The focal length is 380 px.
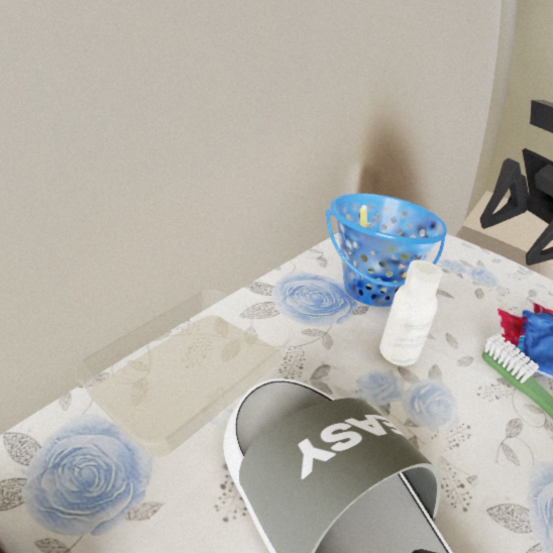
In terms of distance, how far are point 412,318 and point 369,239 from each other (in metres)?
0.100

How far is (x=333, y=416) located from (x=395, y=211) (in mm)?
343

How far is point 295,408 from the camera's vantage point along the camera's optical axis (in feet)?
0.909

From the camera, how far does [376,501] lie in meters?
0.218

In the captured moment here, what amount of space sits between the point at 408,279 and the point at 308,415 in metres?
0.170

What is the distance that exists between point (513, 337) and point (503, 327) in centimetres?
2.1

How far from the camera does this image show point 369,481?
6.37 inches

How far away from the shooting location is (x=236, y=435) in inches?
9.71

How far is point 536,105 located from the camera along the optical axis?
10.88 inches

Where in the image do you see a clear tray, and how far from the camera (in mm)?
(170,352), 353 mm

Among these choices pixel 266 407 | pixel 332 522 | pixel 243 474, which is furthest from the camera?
pixel 266 407

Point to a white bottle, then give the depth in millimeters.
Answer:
[412, 329], 338 millimeters

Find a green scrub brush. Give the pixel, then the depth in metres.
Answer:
[509,370], 0.351 metres

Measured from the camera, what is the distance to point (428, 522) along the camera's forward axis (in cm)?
19.6

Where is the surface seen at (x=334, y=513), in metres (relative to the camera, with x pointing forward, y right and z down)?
(0.157, 0.030, 0.111)

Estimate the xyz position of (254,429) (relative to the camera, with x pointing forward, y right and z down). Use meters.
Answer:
(0.257, -0.014, 0.109)

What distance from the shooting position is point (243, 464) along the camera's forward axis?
0.720 ft

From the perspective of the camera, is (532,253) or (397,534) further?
(532,253)

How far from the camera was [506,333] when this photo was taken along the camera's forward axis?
42.3cm

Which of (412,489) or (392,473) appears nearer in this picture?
(392,473)

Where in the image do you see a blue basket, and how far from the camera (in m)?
[348, 204], 0.478 m
